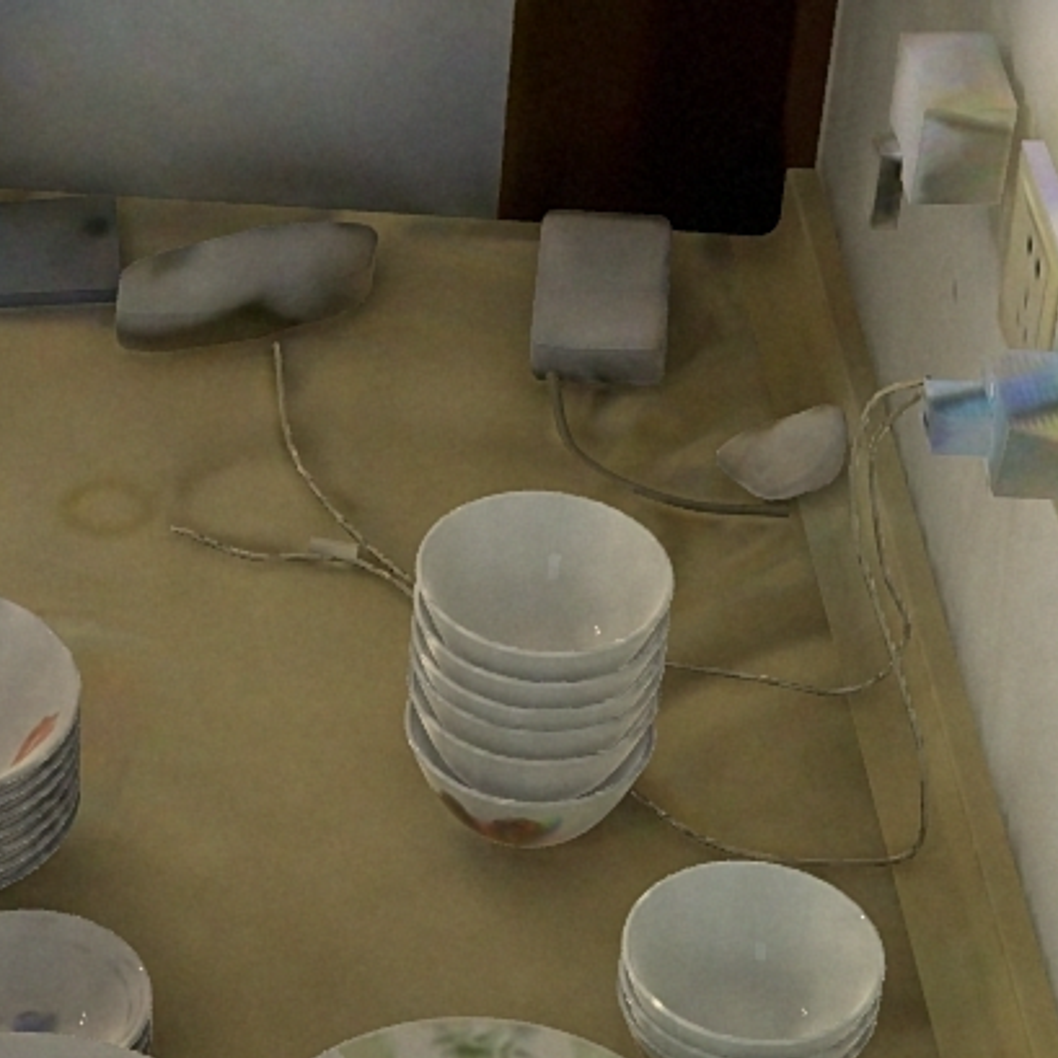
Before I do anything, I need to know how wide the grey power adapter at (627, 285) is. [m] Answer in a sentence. The estimated width of the grey power adapter at (627, 285) is 0.07 m.
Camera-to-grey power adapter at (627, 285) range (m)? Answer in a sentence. The grey power adapter at (627, 285) is at a depth of 2.44 m.
